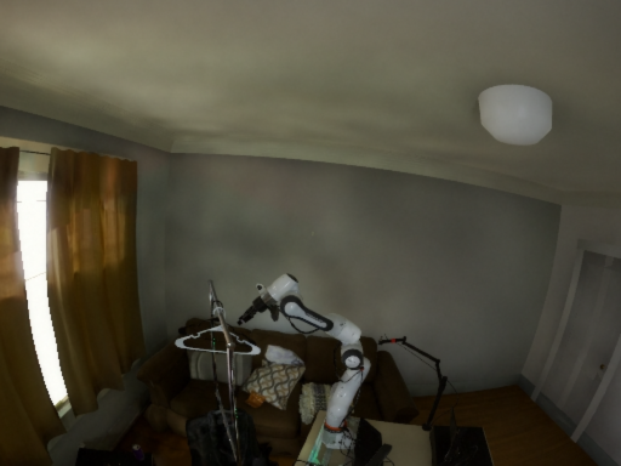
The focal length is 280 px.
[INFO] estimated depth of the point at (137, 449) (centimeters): 119
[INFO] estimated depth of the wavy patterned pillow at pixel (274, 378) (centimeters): 219
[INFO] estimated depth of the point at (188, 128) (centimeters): 217
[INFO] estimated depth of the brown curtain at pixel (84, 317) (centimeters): 135
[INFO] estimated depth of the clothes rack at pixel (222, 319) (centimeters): 110
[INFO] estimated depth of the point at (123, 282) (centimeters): 176
